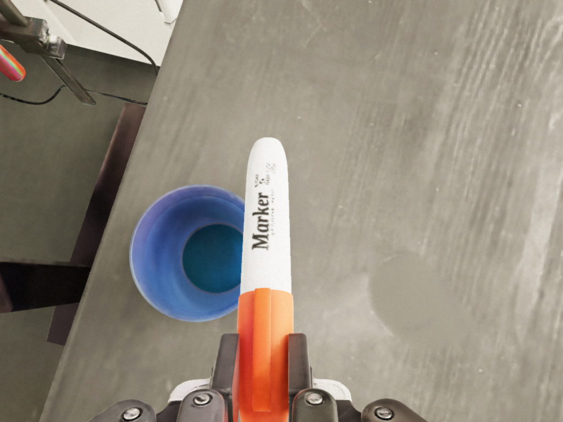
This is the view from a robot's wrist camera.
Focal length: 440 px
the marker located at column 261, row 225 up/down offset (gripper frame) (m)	0.04 up
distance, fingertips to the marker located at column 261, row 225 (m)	0.06
